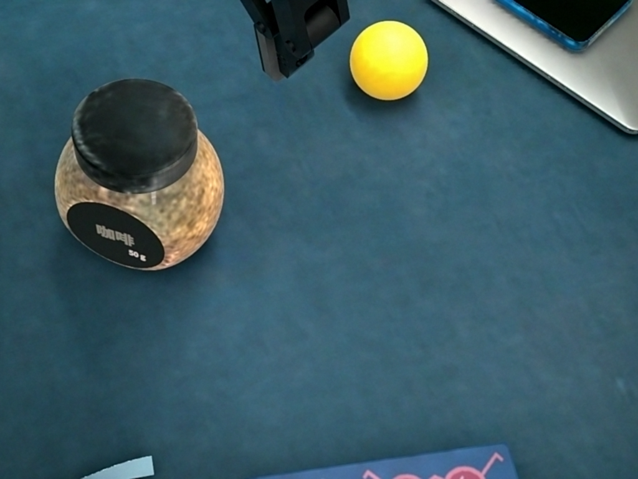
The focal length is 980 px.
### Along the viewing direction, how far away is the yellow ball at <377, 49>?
Approx. 61.8 centimeters

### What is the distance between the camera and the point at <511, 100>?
Approx. 66.8 centimeters

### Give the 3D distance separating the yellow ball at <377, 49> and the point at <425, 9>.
Approx. 10.7 centimeters

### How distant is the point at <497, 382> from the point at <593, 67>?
Approx. 24.9 centimeters

